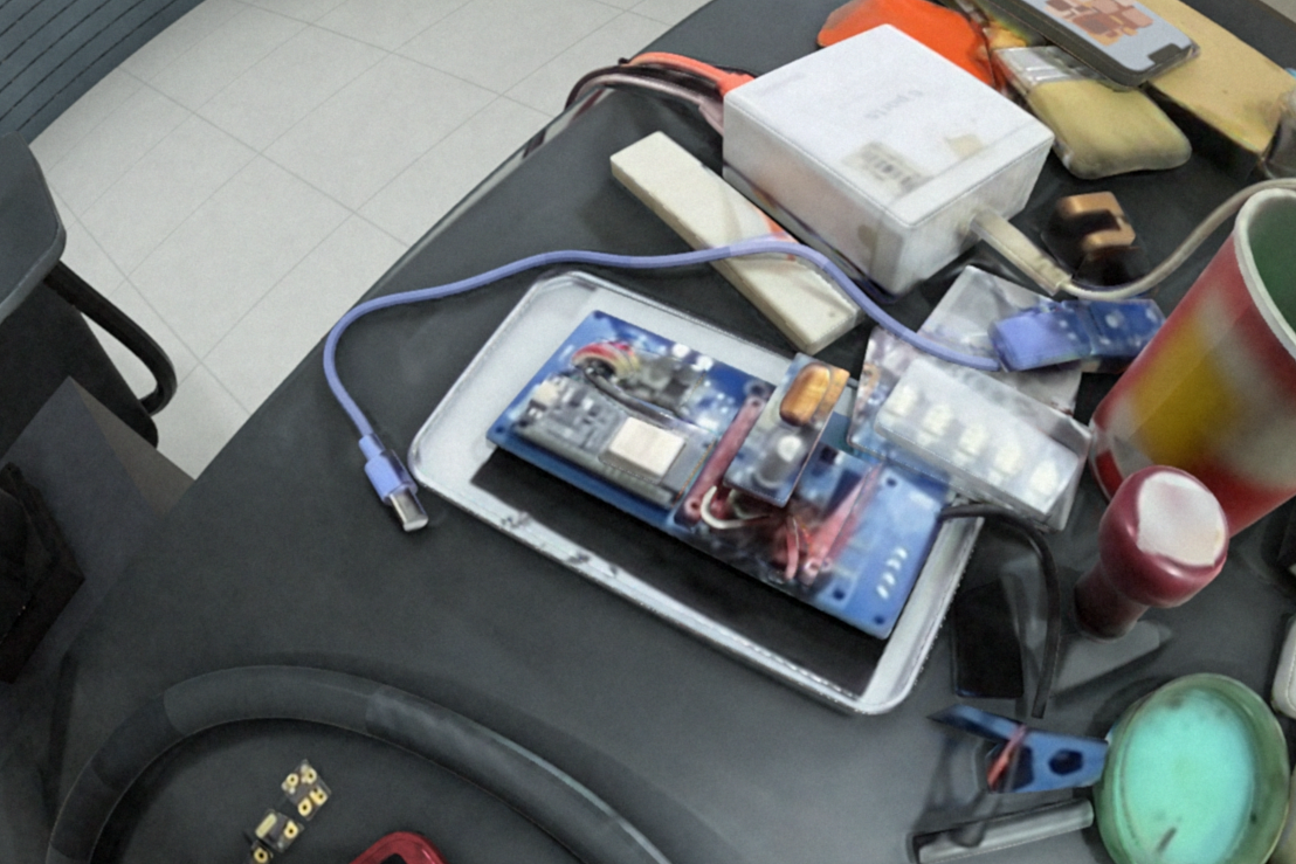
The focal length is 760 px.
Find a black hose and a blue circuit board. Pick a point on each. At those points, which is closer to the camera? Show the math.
Black hose: pixel (84, 821), depth ≈ 16.8 cm
Blue circuit board: pixel (710, 436), depth ≈ 22.4 cm
Comparison: 16.8 < 22.4
Closer to the camera: black hose
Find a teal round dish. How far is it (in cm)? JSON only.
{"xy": [1206, 773], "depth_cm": 19.0}
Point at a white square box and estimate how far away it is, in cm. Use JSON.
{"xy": [867, 199], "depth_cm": 22.8}
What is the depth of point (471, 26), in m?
1.525
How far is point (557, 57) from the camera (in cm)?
145.0
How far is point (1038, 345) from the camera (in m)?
0.230
